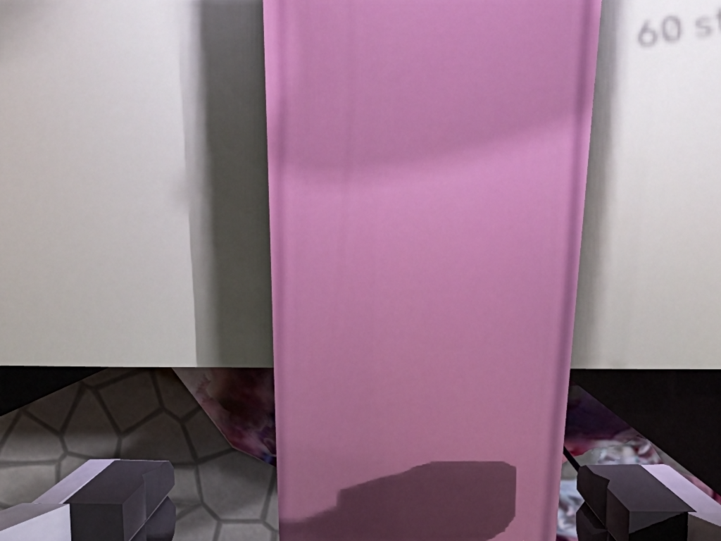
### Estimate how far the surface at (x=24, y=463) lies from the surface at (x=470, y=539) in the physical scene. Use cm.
136.7

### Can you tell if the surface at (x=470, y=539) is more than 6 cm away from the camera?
yes

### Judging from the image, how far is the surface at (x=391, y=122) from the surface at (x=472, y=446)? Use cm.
7.2

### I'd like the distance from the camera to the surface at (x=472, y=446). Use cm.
9.9

